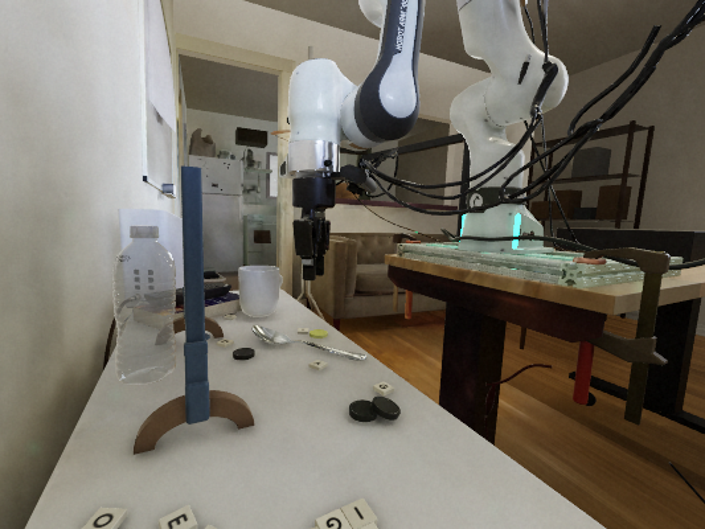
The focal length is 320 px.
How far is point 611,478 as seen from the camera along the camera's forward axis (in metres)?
1.111

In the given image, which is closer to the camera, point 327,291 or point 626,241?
point 626,241

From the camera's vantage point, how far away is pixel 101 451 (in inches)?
10.82

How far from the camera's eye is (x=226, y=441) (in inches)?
11.65

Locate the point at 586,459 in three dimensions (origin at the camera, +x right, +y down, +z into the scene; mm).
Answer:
(846, 707, 1194)

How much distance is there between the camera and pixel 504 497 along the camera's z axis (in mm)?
250

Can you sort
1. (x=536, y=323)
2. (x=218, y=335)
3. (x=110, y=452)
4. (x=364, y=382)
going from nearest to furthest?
(x=110, y=452), (x=364, y=382), (x=218, y=335), (x=536, y=323)

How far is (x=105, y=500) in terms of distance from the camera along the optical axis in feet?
0.749

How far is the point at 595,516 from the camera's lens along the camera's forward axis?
0.959 m

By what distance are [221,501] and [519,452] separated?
4.319 feet

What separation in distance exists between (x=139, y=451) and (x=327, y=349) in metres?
0.269

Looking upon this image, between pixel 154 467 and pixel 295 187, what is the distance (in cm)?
40.8

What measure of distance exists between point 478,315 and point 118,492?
2.162ft

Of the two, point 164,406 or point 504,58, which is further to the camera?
point 504,58

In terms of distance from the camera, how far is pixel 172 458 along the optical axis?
0.272 meters

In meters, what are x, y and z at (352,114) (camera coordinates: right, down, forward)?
(-0.001, -0.233, 0.503)

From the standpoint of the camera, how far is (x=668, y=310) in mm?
1268
